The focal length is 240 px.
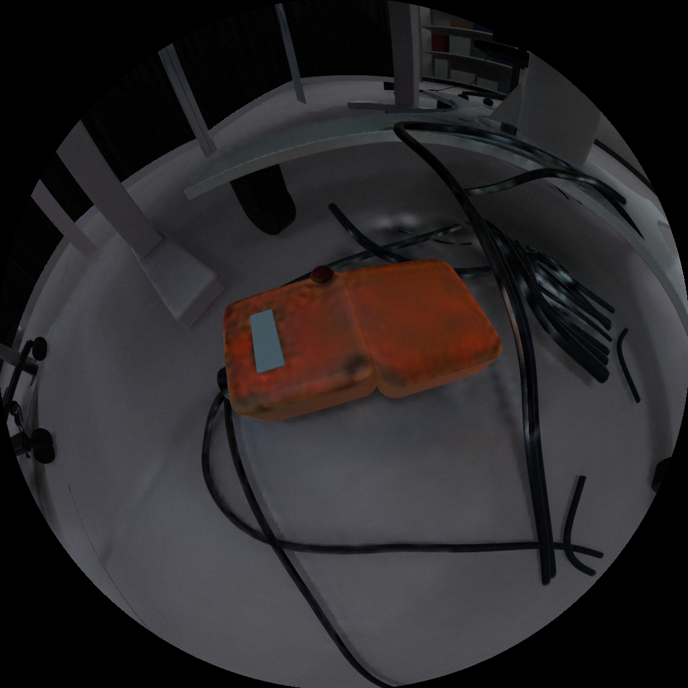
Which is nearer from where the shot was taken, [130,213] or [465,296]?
[465,296]

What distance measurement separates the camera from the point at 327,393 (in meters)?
0.122

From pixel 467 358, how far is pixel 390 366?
0.048m

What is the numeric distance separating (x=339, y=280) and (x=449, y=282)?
77 mm

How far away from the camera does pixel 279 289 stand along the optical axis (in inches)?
5.76

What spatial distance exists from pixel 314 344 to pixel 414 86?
3.241ft

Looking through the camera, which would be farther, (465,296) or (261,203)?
(261,203)

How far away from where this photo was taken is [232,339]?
0.135 meters

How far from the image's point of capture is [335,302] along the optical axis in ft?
0.448

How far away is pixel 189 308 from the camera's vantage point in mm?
222

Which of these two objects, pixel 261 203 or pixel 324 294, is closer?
pixel 324 294

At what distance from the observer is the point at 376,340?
127mm

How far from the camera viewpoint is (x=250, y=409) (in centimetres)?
11.8

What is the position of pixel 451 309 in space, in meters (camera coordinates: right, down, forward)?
(0.069, -0.022, 0.141)

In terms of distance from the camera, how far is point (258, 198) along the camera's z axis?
0.216m

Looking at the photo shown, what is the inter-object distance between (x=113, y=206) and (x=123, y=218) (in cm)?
2.7

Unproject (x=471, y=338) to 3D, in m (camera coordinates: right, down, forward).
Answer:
(0.078, -0.003, 0.132)
